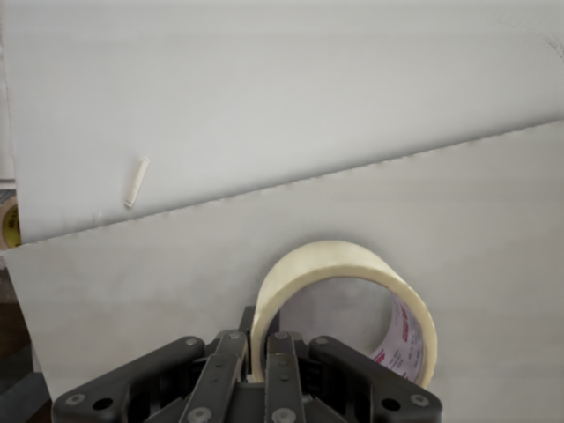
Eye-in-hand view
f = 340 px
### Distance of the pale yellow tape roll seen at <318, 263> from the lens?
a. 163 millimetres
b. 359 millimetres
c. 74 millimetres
a.

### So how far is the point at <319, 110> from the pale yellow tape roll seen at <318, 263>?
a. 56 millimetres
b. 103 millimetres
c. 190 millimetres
b.

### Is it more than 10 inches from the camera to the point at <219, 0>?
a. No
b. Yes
a.

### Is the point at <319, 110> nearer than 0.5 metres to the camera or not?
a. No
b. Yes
b.

